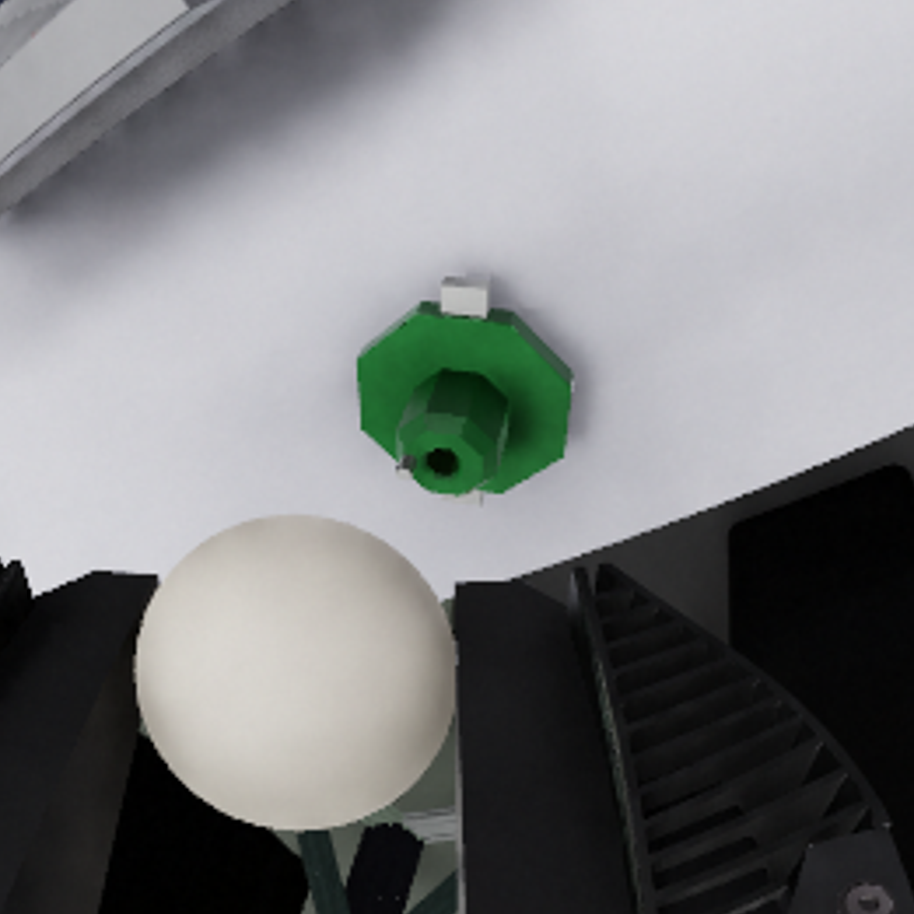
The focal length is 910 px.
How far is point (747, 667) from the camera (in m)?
0.084
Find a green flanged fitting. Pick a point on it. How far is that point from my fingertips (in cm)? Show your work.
Where the fingertips would meet: at (306, 590), depth ~ 11.6 cm
Green flanged fitting: at (485, 421), depth ~ 22.5 cm
Ahead = object depth - fingertip depth = 22.5 - 11.6 = 10.9 cm
Right of the fingertips ~ 2.9 cm
Down from the fingertips ~ -1.1 cm
Total distance = sqrt(ahead**2 + right**2 + down**2) = sqrt(10.9**2 + 2.9**2 + (-1.1)**2) = 11.3 cm
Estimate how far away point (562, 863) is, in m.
0.068
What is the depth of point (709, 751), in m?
0.079
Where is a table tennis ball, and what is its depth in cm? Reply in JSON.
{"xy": [267, 726], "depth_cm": 8.6}
